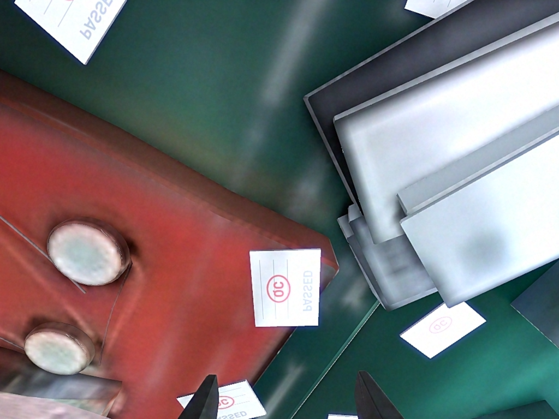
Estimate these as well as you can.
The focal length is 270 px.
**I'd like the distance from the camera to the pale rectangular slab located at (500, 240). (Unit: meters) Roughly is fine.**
Looks like 0.11 m.

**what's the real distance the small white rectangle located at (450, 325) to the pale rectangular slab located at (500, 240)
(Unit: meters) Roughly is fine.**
I'd say 0.10 m.

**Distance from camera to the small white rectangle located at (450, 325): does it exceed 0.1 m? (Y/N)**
Y

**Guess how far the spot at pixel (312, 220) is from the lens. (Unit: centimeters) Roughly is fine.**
15 cm from the camera.

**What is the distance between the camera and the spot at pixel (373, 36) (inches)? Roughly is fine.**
It's roughly 5 in from the lens.

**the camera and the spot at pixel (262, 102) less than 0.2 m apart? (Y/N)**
Y

